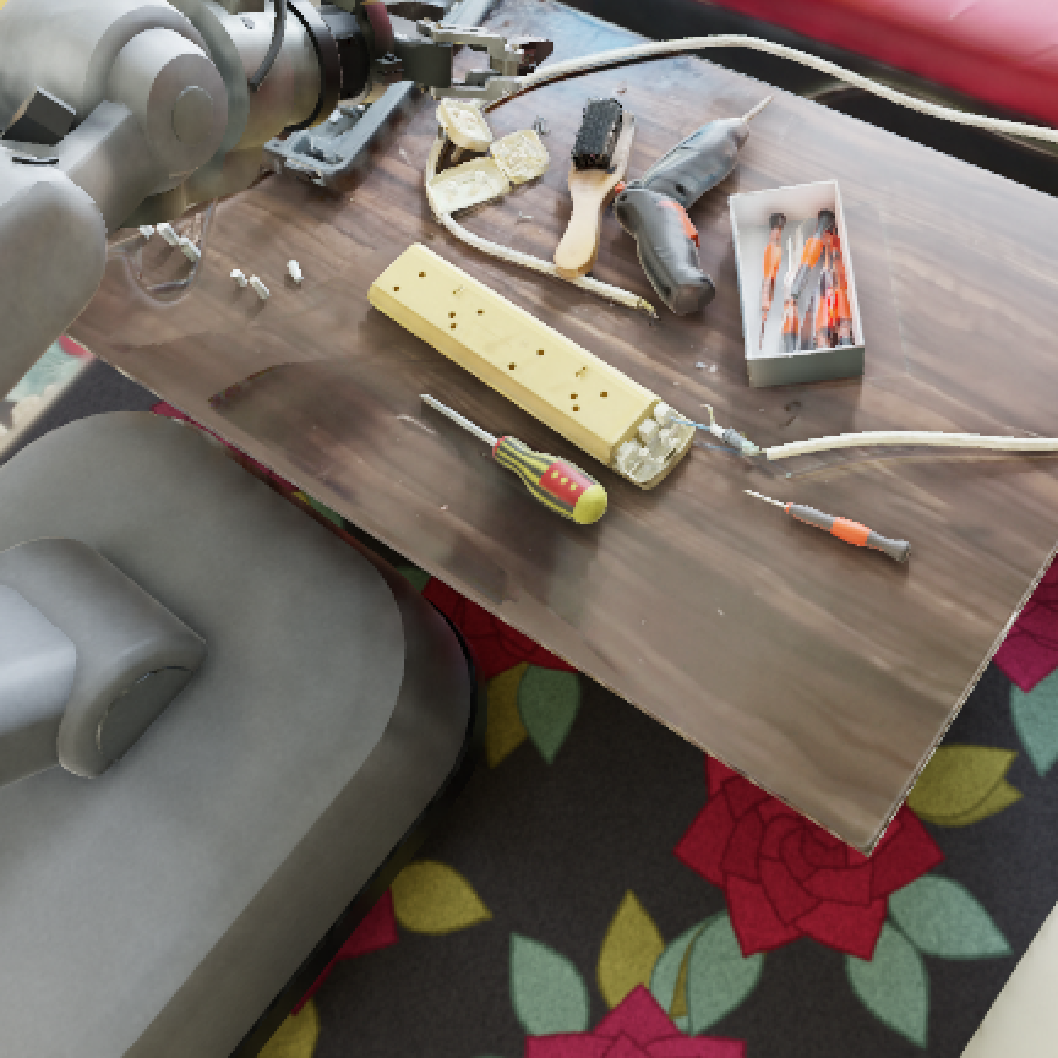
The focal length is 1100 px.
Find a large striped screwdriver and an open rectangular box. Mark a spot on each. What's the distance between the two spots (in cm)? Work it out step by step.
Large striped screwdriver: pixel (562, 476), depth: about 78.1 cm
Open rectangular box: pixel (824, 363), depth: about 80.6 cm
Gap across the image: about 20.7 cm
Depth gap = 80.6 - 78.1 = 2.5 cm
Total distance = sqrt(gap across the image^2 + depth gap^2) = sqrt(20.7^2 + 2.5^2) = 20.9 cm
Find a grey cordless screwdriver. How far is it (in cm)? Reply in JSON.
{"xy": [686, 292], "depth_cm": 83.9}
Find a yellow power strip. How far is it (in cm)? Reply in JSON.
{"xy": [642, 451], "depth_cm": 80.3}
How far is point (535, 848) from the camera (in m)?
1.17
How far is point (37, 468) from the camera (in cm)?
114.4
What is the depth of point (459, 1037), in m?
1.10
